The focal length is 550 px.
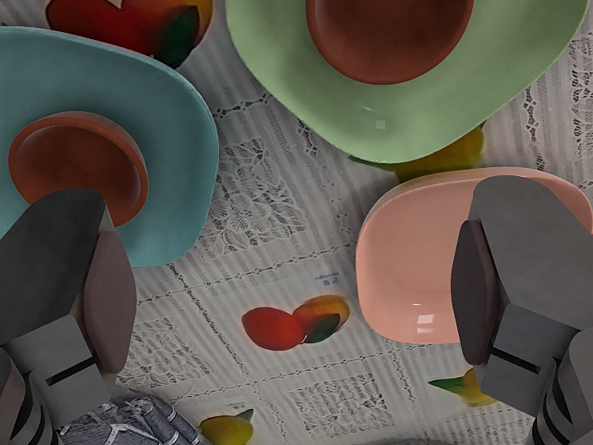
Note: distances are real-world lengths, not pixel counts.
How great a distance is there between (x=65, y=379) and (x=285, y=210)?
9.64 inches

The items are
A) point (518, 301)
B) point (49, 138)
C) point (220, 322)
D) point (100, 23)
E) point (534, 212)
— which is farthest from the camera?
point (220, 322)

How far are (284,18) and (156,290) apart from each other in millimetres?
225

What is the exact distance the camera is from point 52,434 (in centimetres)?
11.9

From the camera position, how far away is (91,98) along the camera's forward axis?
0.306 meters

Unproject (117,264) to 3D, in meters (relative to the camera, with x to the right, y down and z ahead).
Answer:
(-0.046, 0.011, 0.140)

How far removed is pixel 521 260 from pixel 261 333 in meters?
0.338

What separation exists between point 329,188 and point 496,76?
118 mm

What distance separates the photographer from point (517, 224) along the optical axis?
0.431ft

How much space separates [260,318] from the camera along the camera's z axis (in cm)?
42.9

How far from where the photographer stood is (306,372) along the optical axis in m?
0.474

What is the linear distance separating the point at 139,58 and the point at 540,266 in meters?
0.210

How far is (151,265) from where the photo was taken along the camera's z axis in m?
0.349

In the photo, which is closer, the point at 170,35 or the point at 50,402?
the point at 50,402

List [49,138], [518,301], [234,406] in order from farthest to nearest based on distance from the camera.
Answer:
[234,406], [49,138], [518,301]

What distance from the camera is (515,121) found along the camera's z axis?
0.319 metres

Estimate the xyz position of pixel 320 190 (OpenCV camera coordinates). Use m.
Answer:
(0.015, -0.020, 0.351)

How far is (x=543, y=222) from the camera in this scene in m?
0.132

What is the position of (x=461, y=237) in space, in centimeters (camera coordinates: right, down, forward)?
(4.3, 0.4, 14.2)

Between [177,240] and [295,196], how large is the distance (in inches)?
3.16

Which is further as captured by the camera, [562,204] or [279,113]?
[279,113]

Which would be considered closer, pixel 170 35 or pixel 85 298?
pixel 85 298

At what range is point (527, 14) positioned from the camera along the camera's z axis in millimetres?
272
